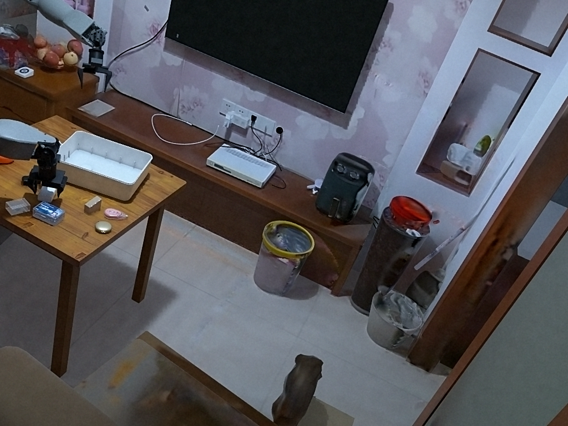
Straight-line distance, the clear plastic box at <13, 209> to the white storage tray at <120, 178>? Answer: 45 cm
Give the depth of the white storage tray at <120, 178> relative to the camera. Answer: 220 cm
How far is the blue dental floss box at <42, 212> from me, looking through this camera? Answer: 187 cm
The spot at <72, 256> is less than 90 cm from camera, true? (Y/N) Answer: N
Need to know the nearer one: the spot at <92, 156> or the spot at <70, 223>. Answer: the spot at <70, 223>
Need depth of the clear plastic box at <13, 209> from the camera. Answer: 185 cm
